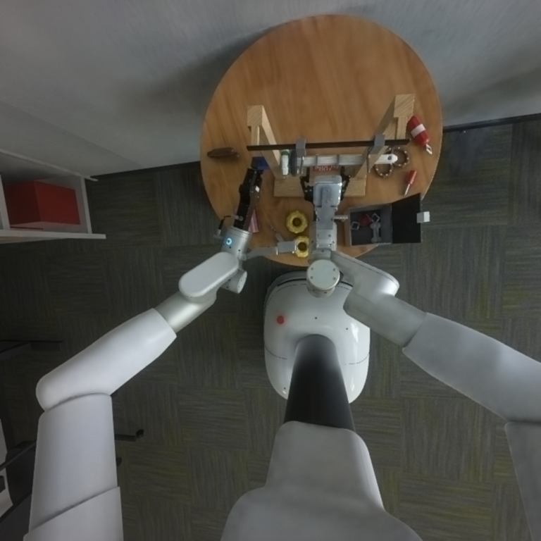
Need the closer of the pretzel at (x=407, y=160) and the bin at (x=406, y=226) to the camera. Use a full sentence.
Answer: The nearer to the camera, of the pretzel at (x=407, y=160) and the bin at (x=406, y=226), is the bin.
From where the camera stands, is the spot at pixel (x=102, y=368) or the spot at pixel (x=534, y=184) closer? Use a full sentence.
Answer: Between the spot at pixel (x=102, y=368) and the spot at pixel (x=534, y=184), the lens is nearest to the spot at pixel (x=102, y=368).
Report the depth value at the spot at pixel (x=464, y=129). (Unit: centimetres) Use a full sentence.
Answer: The picture puts the spot at pixel (x=464, y=129) at a depth of 113.7 centimeters.
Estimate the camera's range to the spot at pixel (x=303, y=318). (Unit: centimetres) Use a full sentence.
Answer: The scene depth at the spot at pixel (x=303, y=318) is 94.0 centimeters.
